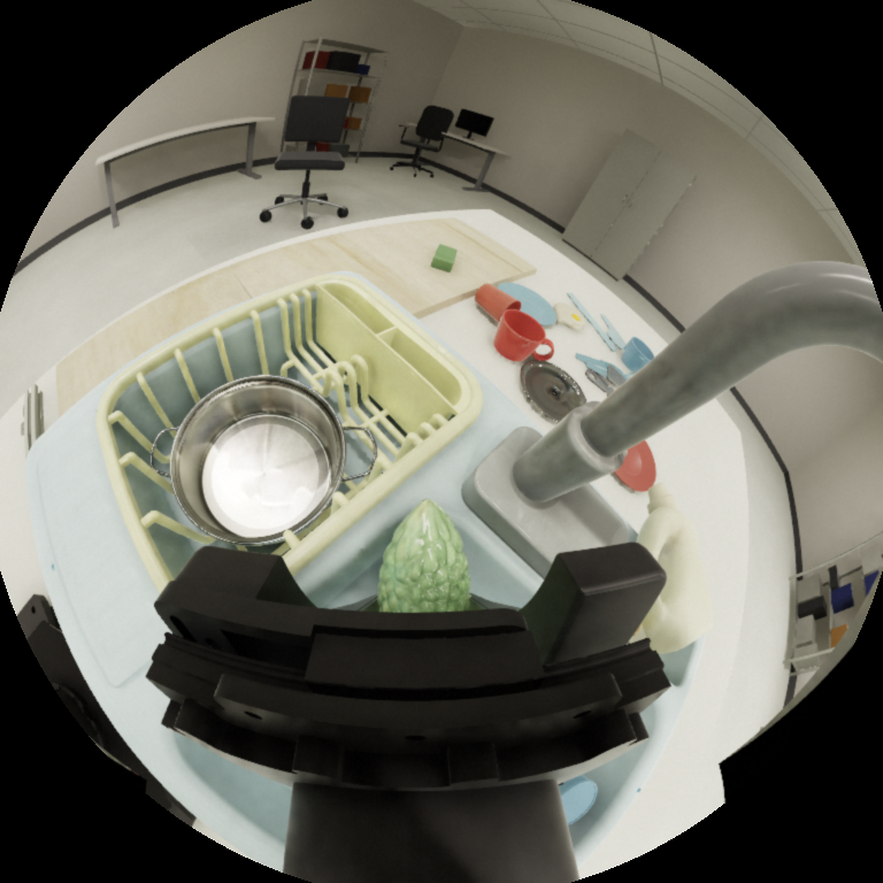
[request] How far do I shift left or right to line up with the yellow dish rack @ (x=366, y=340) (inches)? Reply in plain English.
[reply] The left/right displacement of the yellow dish rack @ (x=366, y=340) relative to the tool tip is 1.2 inches left.
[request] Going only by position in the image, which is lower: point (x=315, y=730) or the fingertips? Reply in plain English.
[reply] In the image, point (x=315, y=730) appears lower than the fingertips.
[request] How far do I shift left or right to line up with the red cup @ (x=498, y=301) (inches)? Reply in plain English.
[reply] The left/right displacement of the red cup @ (x=498, y=301) relative to the tool tip is 3.9 inches right.
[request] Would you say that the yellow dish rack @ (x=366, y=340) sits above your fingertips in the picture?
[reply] Yes.
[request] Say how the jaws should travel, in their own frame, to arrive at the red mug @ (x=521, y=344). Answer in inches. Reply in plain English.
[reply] The fingertips will meet the red mug @ (x=521, y=344) after a gripper-frame move of 4.4 inches right, 4.1 inches up and 9.3 inches forward.
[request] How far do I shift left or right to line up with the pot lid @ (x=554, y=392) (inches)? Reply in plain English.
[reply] The left/right displacement of the pot lid relative to the tool tip is 6.1 inches right.
